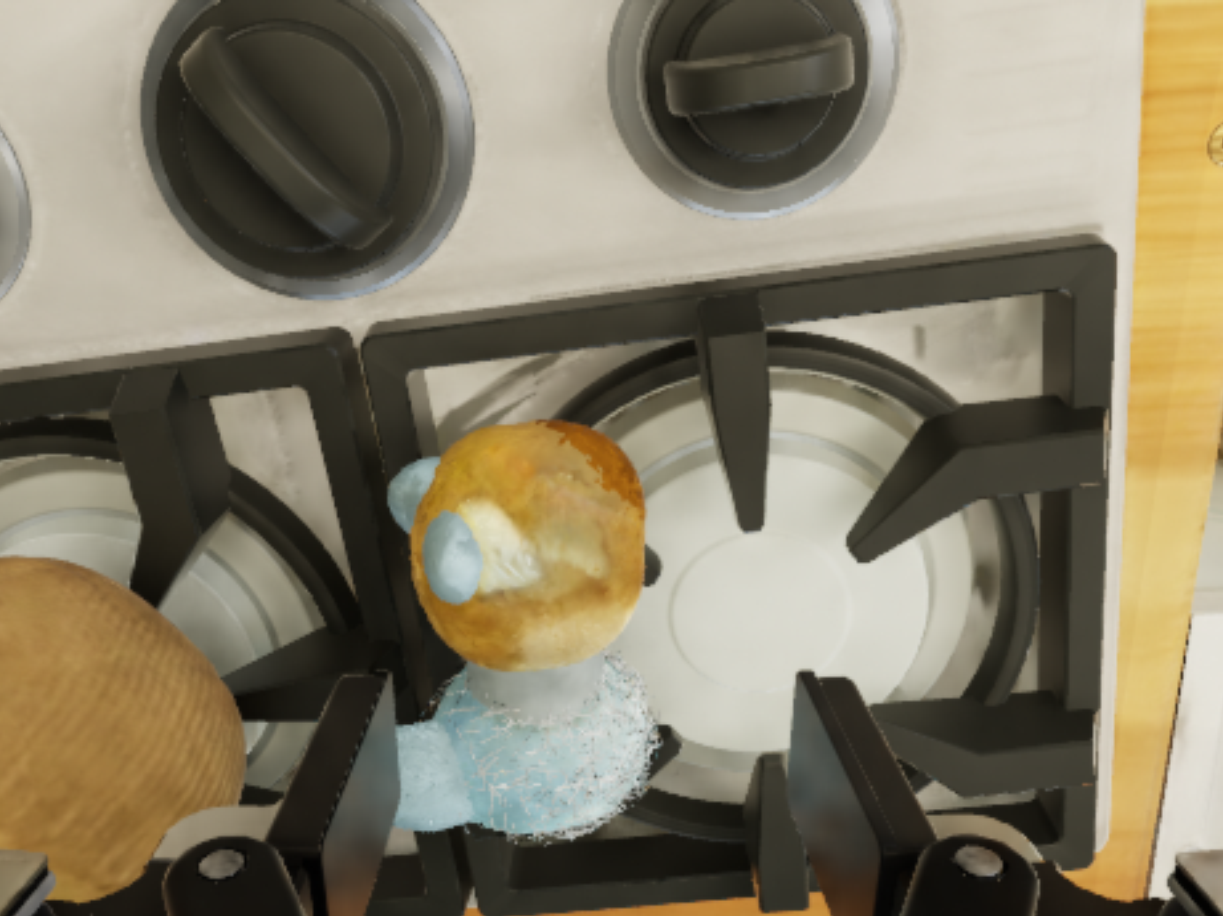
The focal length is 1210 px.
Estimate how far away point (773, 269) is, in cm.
22.6
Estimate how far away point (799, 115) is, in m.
0.201
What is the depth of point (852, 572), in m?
0.247
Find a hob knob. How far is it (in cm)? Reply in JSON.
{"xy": [266, 96], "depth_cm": 20.0}
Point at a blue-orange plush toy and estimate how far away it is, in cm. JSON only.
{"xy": [508, 752], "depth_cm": 20.8}
